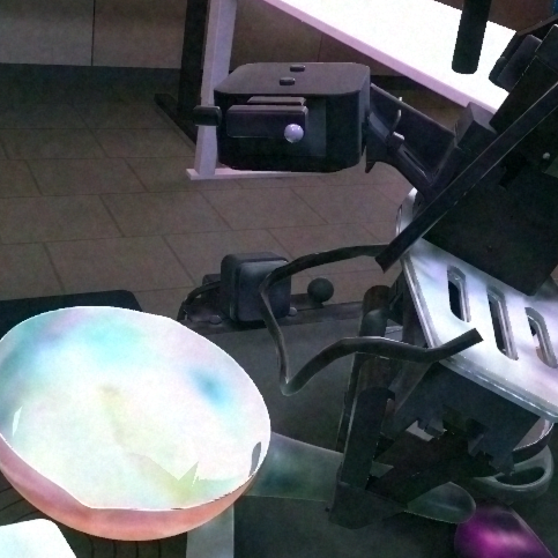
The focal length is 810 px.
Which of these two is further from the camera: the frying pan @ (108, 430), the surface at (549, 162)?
The frying pan @ (108, 430)

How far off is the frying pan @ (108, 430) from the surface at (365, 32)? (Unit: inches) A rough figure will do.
Around 67 inches

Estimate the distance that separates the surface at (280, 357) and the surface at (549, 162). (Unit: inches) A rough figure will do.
Around 4 inches

